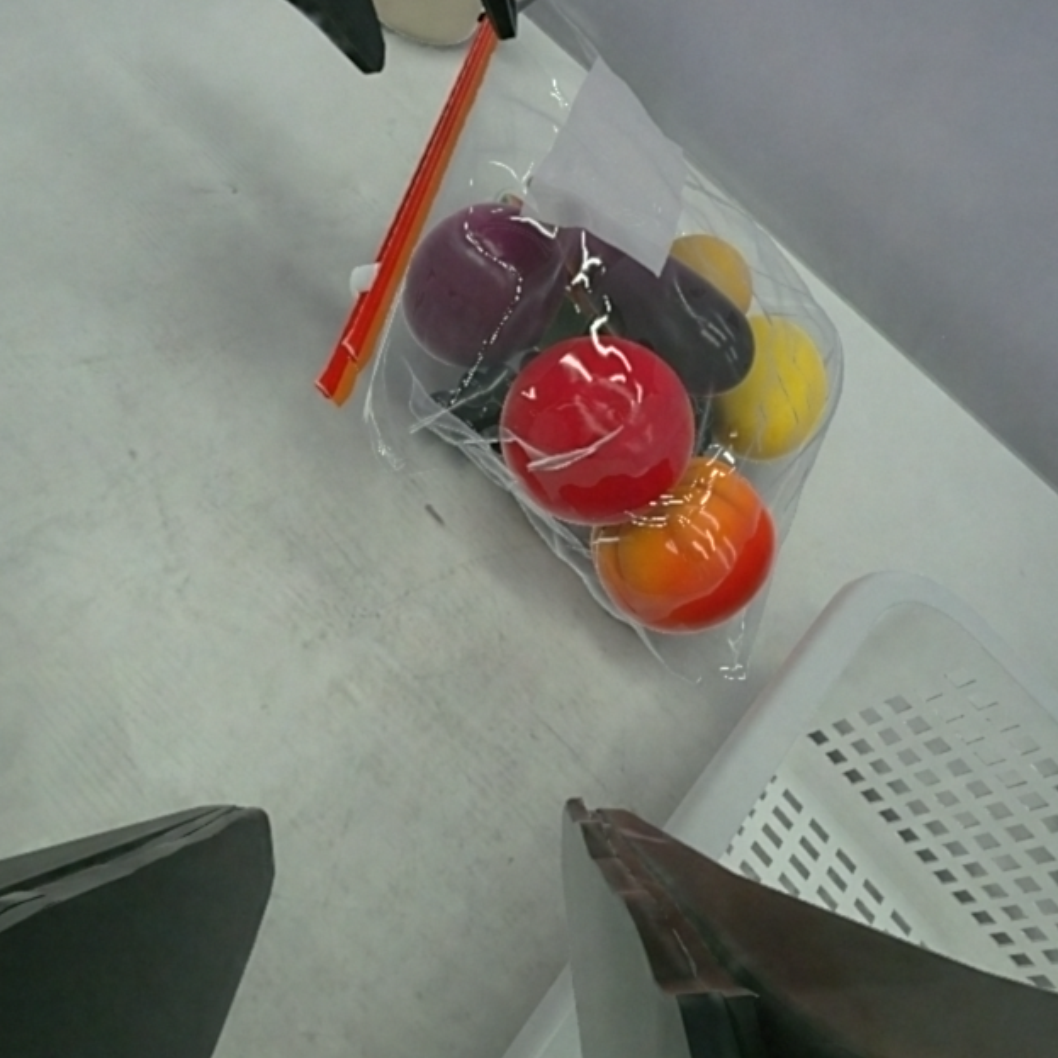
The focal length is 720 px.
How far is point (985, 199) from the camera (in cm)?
46.5
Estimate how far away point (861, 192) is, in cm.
51.0
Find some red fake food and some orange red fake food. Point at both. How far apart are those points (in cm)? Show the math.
Red fake food: pixel (617, 489), depth ≈ 25.7 cm
Orange red fake food: pixel (744, 571), depth ≈ 27.6 cm
Difference in the image plane ≈ 6.1 cm
Depth difference = 27.6 - 25.7 = 1.9 cm
Straight-line distance = sqrt(difference in the image plane^2 + depth difference^2) = sqrt(6.1^2 + 1.9^2) = 6.4 cm
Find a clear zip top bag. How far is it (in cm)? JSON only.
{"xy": [661, 326], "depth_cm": 24.6}
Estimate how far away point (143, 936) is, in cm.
6.4
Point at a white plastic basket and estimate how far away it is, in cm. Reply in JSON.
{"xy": [894, 641], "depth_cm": 27.2}
